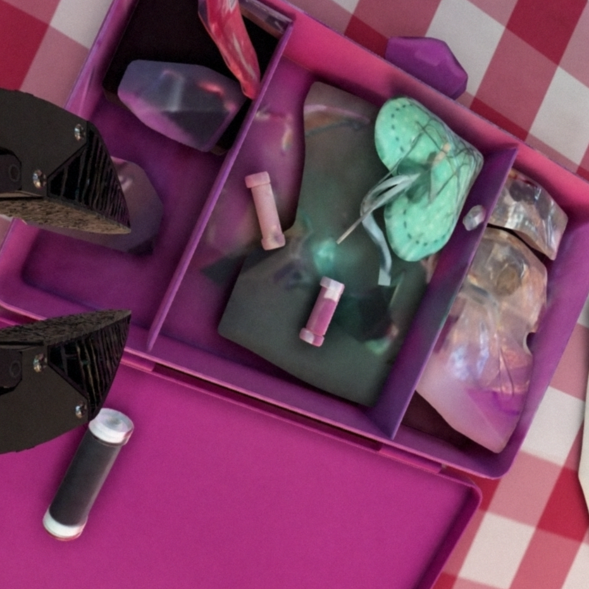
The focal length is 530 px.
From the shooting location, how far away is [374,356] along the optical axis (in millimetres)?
295

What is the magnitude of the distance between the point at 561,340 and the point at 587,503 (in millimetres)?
152

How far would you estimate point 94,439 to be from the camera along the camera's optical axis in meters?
0.241

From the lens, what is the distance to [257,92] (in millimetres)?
237

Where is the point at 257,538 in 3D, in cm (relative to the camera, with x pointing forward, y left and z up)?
(29.7, 2.1, -13.5)

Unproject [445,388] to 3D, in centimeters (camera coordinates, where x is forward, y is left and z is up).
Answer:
(28.8, -8.1, -5.0)

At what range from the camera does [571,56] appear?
32.9 cm

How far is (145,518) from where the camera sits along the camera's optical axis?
0.278 m

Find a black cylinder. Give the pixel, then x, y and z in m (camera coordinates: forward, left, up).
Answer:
(69, 515), at (0.247, 0.104, -0.102)

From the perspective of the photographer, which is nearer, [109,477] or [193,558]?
[109,477]

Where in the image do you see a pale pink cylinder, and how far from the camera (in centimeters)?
(262,201), 27.0 centimeters

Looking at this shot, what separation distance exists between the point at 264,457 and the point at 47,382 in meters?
0.174

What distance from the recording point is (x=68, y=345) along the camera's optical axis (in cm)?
14.2

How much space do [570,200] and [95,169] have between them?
0.279m

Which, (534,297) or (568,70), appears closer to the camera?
(534,297)

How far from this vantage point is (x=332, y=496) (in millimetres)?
301

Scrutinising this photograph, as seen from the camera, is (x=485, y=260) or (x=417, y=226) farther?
(x=485, y=260)

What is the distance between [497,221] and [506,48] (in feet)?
0.377

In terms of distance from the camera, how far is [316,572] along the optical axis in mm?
313

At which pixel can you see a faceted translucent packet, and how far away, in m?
(185, 112), 0.231 m
